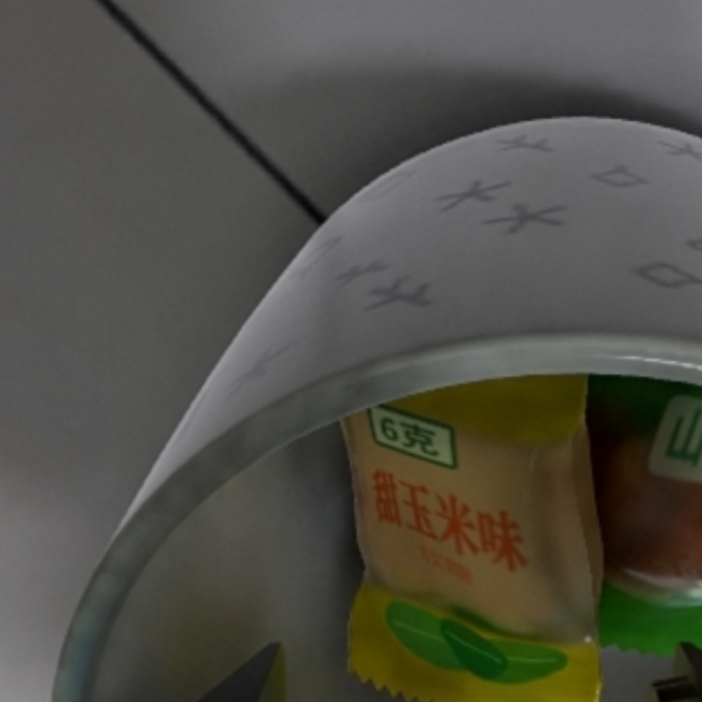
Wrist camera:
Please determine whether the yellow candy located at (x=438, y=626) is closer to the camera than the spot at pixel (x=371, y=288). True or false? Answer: False
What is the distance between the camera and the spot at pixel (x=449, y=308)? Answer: 12.2 cm
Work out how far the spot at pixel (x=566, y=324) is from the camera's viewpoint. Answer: 11.6 cm
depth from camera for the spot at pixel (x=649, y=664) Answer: 19.5 cm
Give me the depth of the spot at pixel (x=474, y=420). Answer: 16.1 cm
